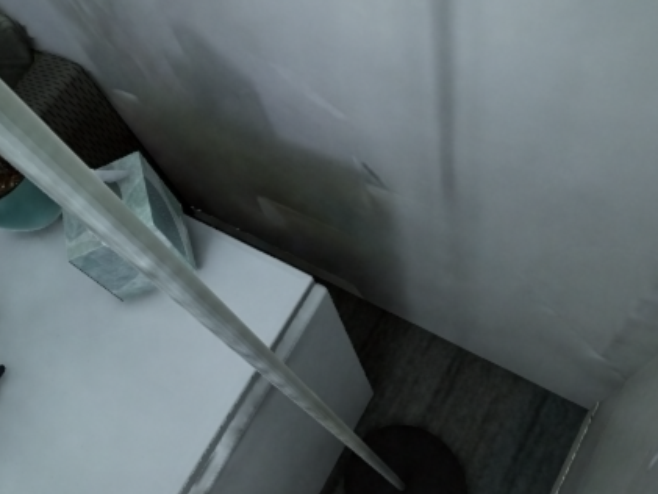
Q1. Which is closer: the spot at pixel (580, 340), the potted plant located at (13, 191)?
A1. the potted plant located at (13, 191)

Q2. the spot at pixel (644, 66) vs the spot at pixel (11, 466), which is further away
A2. the spot at pixel (11, 466)

Q3. What's the length of the vector from the potted plant located at (13, 191) to the spot at pixel (291, 161)?
A3. 428 mm

Q4. Tell me the distance from the camera to the spot at pixel (78, 488).
A4. 594 mm

Q5. Verify: the spot at pixel (525, 183) has smaller depth from the camera than the spot at pixel (291, 161).
A5. yes

Q6. Based on this photo, what's the distance between the spot at pixel (580, 340) and the spot at pixel (78, 488)?
A6. 765 mm

Q7. the depth at the spot at pixel (452, 390)?
A7. 1248 mm

